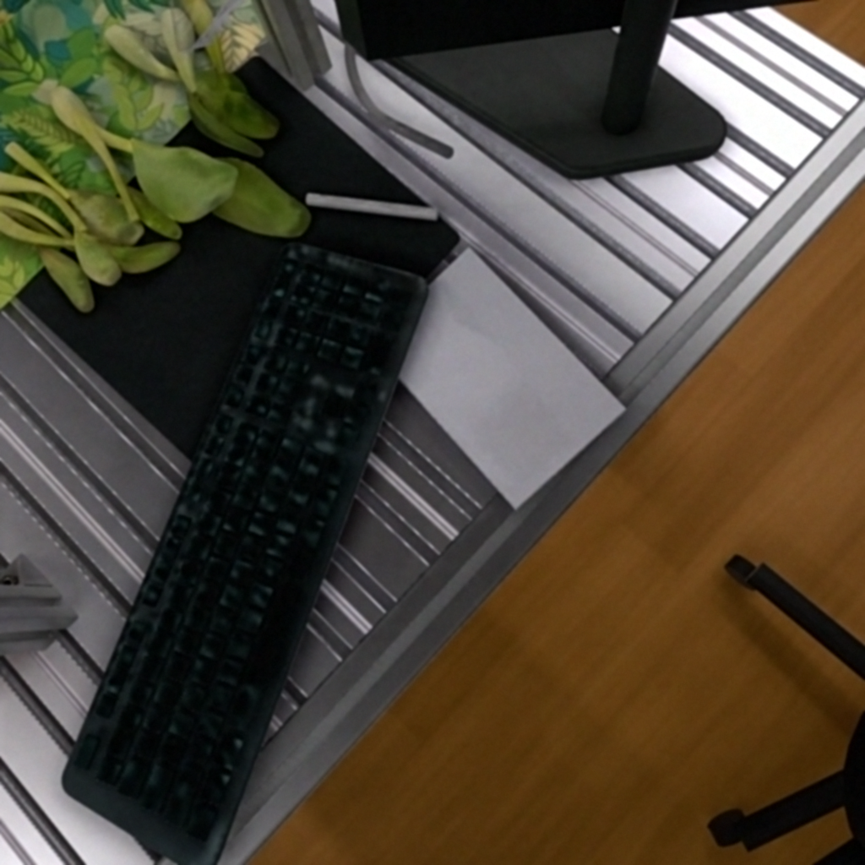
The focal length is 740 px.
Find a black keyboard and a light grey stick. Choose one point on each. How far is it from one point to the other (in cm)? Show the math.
Black keyboard: pixel (330, 329), depth ≈ 48.4 cm
Light grey stick: pixel (367, 204), depth ≈ 52.0 cm
Difference across the image ≈ 9.5 cm
Depth difference = 52.0 − 48.4 = 3.6 cm
Total distance = √(difference across the image² + depth difference²) = √(9.5² + 3.6²) = 10.2 cm
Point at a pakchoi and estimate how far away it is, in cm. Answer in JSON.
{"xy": [100, 254], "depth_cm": 52.1}
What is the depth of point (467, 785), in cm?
113.1
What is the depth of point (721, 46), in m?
0.53
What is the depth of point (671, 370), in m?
0.48
